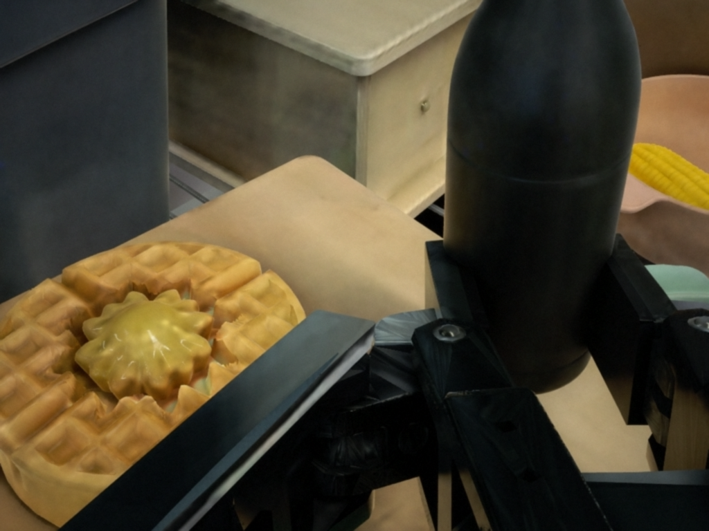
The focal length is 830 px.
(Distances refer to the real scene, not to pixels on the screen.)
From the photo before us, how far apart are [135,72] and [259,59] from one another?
0.290 ft

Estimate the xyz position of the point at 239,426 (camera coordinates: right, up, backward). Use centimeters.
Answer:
(-1.4, -1.9, -10.0)

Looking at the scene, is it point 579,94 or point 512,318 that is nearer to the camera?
point 579,94

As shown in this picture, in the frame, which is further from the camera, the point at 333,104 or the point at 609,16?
the point at 333,104

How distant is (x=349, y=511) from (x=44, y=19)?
0.186m

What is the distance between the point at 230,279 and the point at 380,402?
0.289 ft

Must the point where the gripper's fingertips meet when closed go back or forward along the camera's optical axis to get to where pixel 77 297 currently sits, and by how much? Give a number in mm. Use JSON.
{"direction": "forward", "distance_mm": 23}

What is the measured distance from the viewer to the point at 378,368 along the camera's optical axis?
129 mm

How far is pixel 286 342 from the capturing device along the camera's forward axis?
0.388 feet

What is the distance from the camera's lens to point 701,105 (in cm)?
43.6

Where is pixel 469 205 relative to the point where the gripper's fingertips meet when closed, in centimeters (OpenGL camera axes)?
(-1.4, 1.4, 2.6)

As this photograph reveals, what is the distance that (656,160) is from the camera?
404 mm

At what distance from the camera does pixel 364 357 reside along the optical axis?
12.1cm

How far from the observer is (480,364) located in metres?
0.118

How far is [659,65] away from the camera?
444 mm

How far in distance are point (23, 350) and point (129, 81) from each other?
0.464 ft

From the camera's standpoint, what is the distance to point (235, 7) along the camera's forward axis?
35.5 centimetres

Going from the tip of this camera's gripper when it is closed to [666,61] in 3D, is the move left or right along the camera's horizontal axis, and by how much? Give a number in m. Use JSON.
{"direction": "right", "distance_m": 0.132}

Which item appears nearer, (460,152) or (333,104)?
(460,152)

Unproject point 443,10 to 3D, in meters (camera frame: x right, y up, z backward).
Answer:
(0.038, 0.109, -0.356)

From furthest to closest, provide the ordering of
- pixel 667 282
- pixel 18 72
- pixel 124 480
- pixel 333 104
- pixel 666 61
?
1. pixel 666 61
2. pixel 333 104
3. pixel 667 282
4. pixel 18 72
5. pixel 124 480

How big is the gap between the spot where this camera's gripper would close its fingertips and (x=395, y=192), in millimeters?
256

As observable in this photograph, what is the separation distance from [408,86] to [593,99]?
0.266 m

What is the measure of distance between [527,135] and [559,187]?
0.011 meters

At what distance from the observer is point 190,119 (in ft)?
1.429

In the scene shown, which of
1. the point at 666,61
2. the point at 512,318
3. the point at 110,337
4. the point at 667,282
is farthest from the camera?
the point at 666,61

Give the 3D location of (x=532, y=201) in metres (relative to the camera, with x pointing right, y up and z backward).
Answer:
(0.029, 0.011, -0.138)
